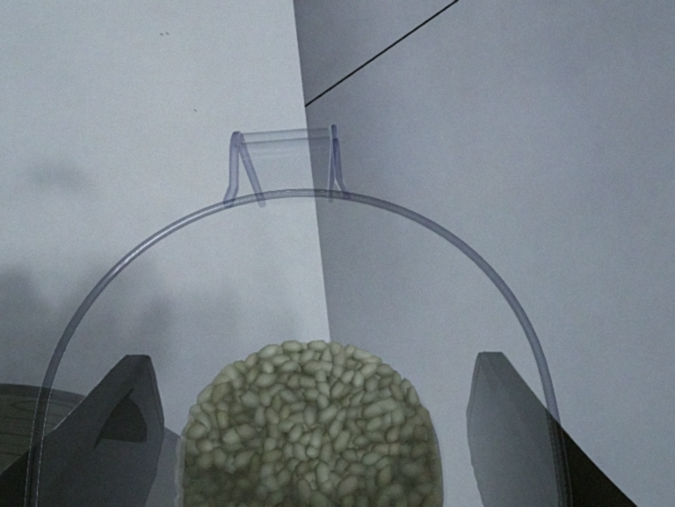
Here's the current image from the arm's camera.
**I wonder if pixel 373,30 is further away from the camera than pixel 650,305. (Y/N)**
Y.

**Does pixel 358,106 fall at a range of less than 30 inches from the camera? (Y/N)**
Y.

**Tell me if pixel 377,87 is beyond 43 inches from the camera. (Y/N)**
N.

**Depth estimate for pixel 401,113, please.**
19 inches.

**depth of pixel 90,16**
14 inches.

